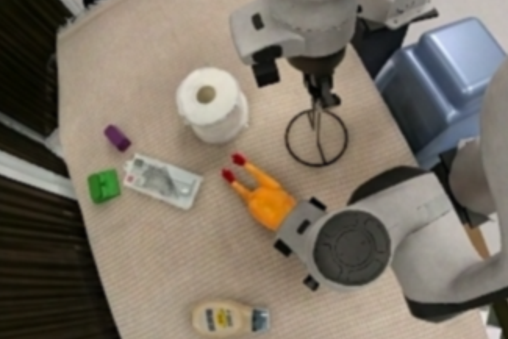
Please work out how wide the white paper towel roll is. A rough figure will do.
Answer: About 0.12 meters
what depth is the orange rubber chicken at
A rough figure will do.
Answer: About 0.62 meters
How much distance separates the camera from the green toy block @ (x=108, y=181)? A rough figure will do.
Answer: About 0.71 meters
